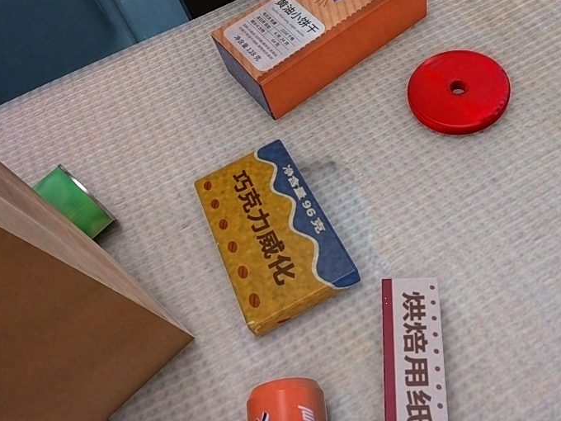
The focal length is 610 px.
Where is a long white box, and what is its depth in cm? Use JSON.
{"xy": [421, 324], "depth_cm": 42.3}
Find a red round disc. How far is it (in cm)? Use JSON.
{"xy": [435, 92], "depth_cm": 56.1}
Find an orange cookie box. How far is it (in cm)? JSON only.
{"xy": [349, 3], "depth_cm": 57.6}
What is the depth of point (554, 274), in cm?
47.1
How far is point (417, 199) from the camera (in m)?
0.523
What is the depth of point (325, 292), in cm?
47.3
